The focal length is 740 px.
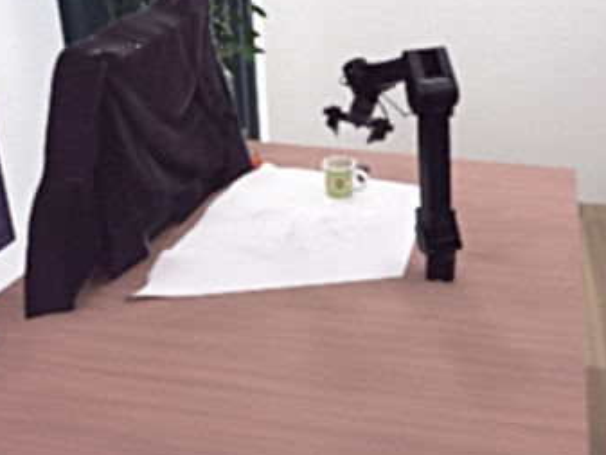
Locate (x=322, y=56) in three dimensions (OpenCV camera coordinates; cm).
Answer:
(10.1, -84.4, 362.4)

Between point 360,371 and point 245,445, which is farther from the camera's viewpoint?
point 360,371

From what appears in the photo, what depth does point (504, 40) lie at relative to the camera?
10.984ft

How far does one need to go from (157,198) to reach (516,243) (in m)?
0.792

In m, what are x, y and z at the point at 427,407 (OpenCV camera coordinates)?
(0.188, 0.270, 1.121)

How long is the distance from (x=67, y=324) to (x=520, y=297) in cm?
83.8

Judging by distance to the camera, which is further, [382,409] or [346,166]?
[346,166]

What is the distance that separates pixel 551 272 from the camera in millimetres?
1472

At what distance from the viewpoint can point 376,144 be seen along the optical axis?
374.2 centimetres

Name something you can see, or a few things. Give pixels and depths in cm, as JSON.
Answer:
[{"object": "white tablecloth", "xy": [261, 207], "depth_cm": 176.8}, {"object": "dark cloth", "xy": [162, 155], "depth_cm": 167.8}, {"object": "coffee cup", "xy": [333, 169], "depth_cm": 180.1}]

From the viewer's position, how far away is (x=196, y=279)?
1.502 metres

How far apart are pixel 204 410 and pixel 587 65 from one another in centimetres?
278.7

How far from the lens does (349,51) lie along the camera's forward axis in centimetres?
357.4

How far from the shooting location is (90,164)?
1.428 meters

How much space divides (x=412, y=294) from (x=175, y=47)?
77.9 centimetres

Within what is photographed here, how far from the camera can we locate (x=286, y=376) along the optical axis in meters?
1.207

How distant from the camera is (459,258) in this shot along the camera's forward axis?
154.4 cm

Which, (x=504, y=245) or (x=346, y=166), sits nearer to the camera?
(x=504, y=245)
